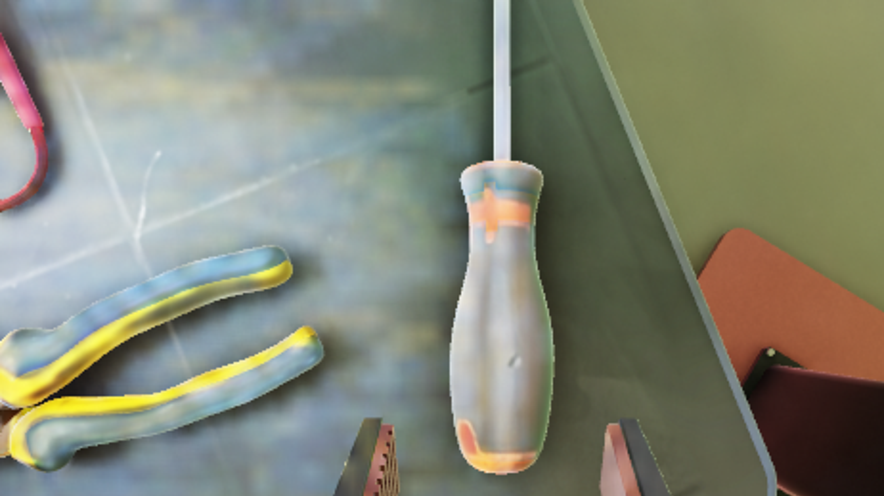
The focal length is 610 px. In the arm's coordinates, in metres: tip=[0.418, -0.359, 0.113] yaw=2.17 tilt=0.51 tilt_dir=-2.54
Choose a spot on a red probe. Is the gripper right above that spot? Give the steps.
Red probe: at (18, 87)
Spot straight below the gripper: (497, 422)
Offset right in the picture ≈ -0.186 m
Offset up in the picture ≈ 0.125 m
Picture right, in the arm's axes = (cos(yaw), sin(yaw)) = (cos(2.17), sin(2.17)) = (-0.564, 0.826)
Picture up, in the arm's axes = (-sin(yaw), cos(yaw)) = (-0.826, -0.564)
Move = offset right · picture right + offset up · picture up = -0.186 · (-0.564, 0.826) + 0.125 · (-0.826, -0.564) = (0.002, -0.224) m
Target = tip + move = (0.418, -0.359) + (0.002, -0.224) = (0.420, -0.583) m
Distance to move = √(0.002² + (-0.224)²) = 0.224 m
Lined up (within 0.02 m)? 0.224 ≥ 0.02, so no
